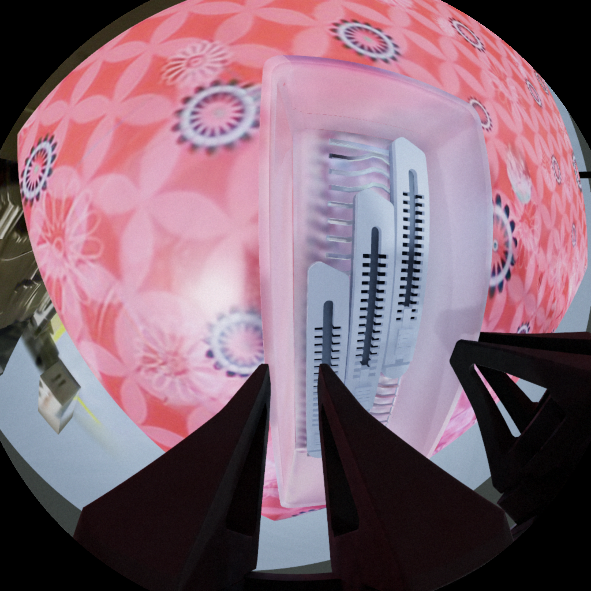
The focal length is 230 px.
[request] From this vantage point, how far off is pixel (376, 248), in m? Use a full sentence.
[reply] The estimated depth of pixel (376, 248) from the camera is 0.120 m.
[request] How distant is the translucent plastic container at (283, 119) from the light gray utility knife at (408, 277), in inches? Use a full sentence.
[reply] The distance from the light gray utility knife at (408, 277) to the translucent plastic container at (283, 119) is 4.4 in.
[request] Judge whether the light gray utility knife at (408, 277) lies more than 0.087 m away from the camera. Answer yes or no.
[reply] yes
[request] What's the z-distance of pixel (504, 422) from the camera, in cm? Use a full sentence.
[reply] From the viewpoint of this photo, pixel (504, 422) is 6.2 cm away.
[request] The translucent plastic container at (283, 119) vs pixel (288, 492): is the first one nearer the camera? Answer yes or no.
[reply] yes
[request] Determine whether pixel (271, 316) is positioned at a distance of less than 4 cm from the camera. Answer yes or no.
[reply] no
